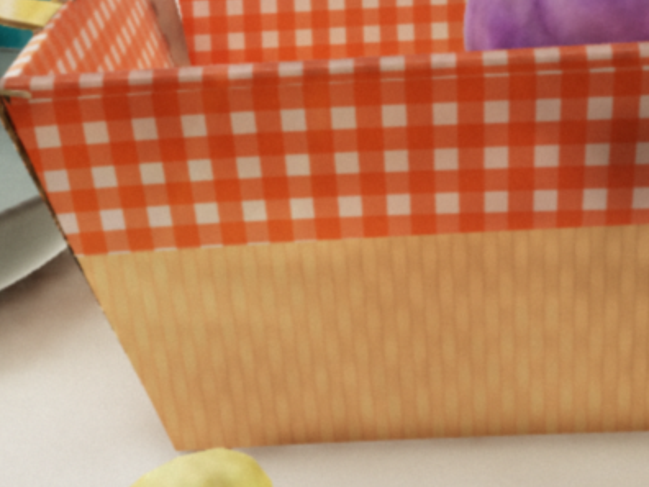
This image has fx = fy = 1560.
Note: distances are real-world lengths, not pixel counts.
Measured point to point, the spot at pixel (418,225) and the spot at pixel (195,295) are five centimetres apart.
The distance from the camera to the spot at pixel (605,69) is thirty-two centimetres.
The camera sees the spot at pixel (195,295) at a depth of thirty-five centimetres.
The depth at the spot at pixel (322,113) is thirty-three centimetres.
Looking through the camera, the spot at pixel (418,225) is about thirty-four centimetres away.
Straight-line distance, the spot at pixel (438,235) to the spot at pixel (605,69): five centimetres.
